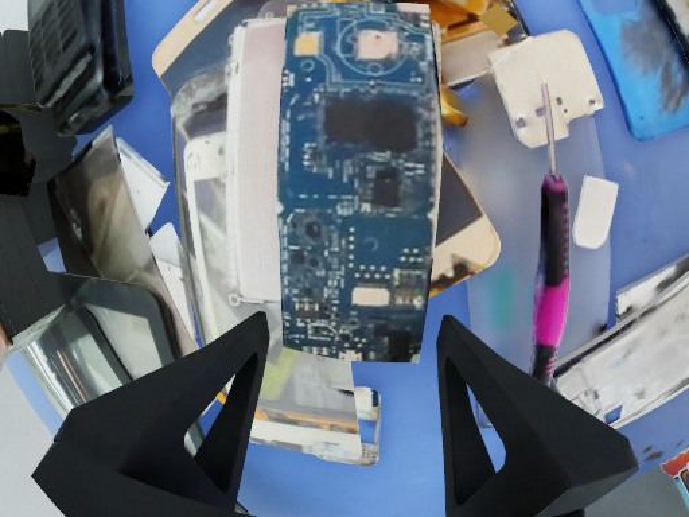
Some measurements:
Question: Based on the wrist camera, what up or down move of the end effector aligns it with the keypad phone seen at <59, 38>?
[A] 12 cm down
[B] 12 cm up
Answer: B

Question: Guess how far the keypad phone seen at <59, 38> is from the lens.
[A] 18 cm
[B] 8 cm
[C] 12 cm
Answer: B

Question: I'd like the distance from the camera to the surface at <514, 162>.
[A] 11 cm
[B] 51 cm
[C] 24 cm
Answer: A

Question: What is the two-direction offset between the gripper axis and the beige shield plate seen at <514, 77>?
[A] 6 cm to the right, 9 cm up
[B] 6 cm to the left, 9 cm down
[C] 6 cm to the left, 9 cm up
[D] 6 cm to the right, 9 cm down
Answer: A

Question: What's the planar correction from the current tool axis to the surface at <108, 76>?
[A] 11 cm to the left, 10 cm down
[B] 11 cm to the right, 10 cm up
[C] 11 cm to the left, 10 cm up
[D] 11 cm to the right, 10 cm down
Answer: C

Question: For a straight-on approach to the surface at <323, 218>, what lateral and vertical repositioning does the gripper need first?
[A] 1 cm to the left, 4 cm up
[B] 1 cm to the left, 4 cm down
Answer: A

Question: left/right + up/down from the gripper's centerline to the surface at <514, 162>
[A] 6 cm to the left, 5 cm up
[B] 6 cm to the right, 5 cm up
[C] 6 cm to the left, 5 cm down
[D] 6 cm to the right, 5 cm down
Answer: B

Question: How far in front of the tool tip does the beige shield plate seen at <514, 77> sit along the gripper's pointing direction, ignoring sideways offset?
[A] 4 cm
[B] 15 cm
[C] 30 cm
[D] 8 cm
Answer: A

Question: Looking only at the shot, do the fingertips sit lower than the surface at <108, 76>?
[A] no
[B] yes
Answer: B

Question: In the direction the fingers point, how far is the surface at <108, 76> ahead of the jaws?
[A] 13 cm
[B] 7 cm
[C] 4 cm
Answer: C

